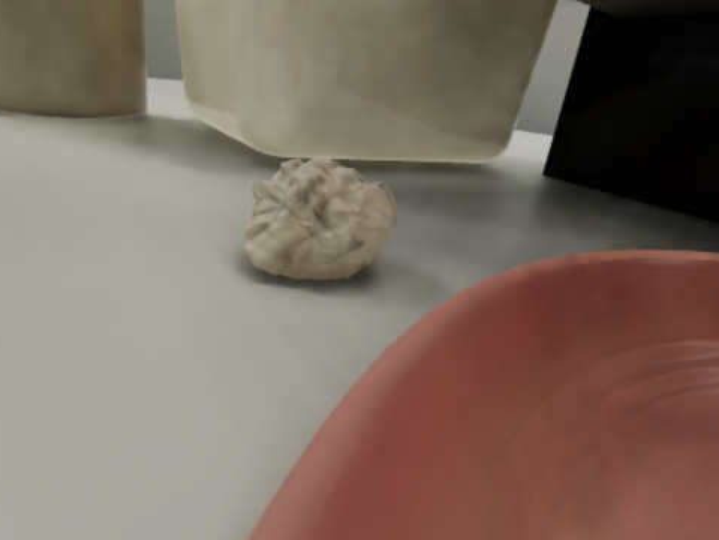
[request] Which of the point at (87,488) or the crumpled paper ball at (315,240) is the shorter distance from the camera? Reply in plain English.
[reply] It's the point at (87,488).
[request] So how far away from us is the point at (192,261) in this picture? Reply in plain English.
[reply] About 12.2 cm.
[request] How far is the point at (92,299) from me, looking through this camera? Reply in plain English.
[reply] Somewhere near 9.8 cm.
